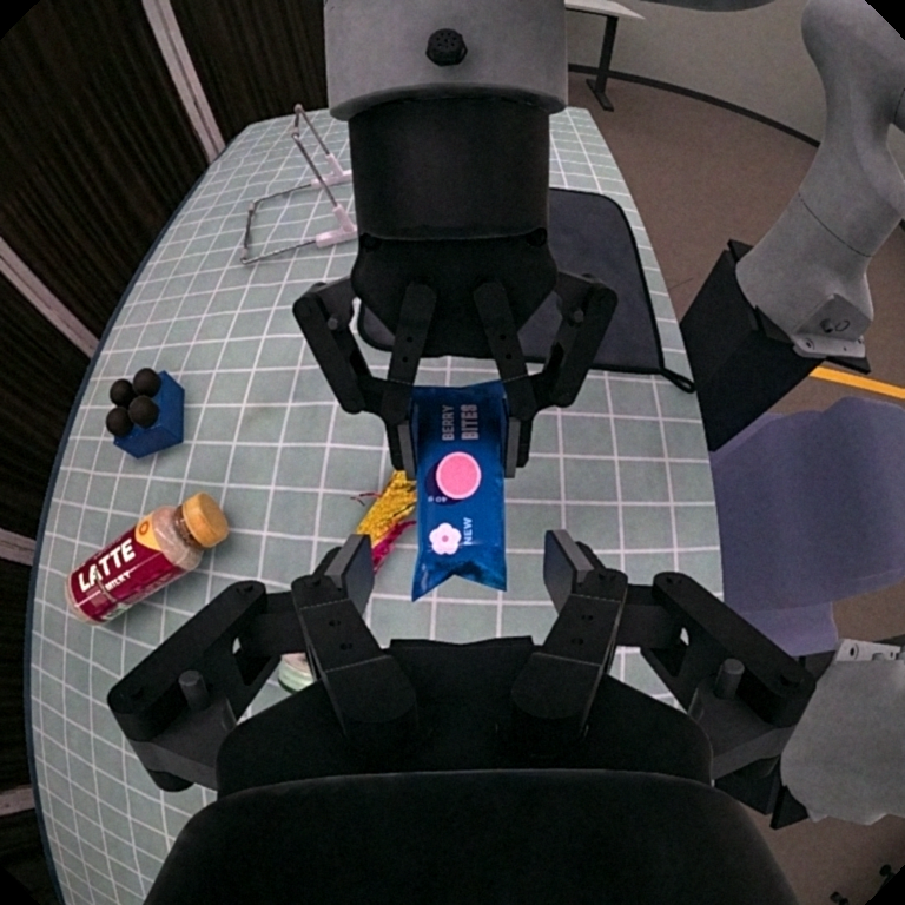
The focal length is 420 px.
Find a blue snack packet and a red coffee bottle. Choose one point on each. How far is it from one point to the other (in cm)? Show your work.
Blue snack packet: at (447, 420), depth: about 21.8 cm
Red coffee bottle: at (96, 602), depth: about 23.9 cm
Difference across the image: about 31.7 cm
Depth difference = 23.9 - 21.8 = 2.1 cm
Straight-line distance = sqrt(difference across the image^2 + depth difference^2) = sqrt(31.7^2 + 2.1^2) = 31.8 cm
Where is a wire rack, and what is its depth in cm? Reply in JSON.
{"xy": [331, 238], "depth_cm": 42.0}
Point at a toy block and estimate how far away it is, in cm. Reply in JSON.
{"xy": [162, 401], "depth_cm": 31.5}
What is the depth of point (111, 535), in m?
0.308
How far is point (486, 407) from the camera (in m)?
0.222
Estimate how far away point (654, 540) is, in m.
0.300
